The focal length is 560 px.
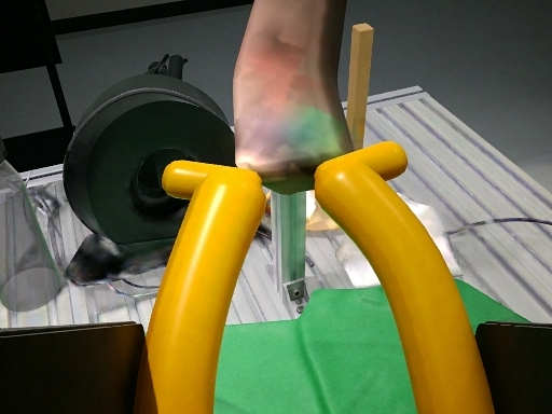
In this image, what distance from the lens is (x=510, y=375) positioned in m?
0.092

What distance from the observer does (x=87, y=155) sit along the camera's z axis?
2.102 ft

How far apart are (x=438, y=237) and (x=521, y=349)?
65.5 centimetres

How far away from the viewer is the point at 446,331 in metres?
0.102

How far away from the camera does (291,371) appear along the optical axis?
0.589 metres

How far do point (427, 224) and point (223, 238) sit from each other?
659 mm

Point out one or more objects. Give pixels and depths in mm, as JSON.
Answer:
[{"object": "wooden bar", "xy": [354, 121], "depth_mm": 671}, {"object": "pliers", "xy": [277, 135], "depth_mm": 127}]

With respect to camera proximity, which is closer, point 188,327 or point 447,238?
point 188,327

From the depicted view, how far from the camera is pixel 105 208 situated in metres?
0.689

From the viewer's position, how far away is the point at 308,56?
0.138m

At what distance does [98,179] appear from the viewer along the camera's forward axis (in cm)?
66.0

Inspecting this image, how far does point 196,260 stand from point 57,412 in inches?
1.72

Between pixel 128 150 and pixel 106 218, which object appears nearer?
pixel 128 150

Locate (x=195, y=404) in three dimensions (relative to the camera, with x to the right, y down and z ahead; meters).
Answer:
(-0.014, 0.034, 0.097)

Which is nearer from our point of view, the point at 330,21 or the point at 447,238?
the point at 330,21

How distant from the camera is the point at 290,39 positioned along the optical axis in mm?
140

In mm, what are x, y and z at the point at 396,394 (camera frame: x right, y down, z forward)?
(120, 186, 560)
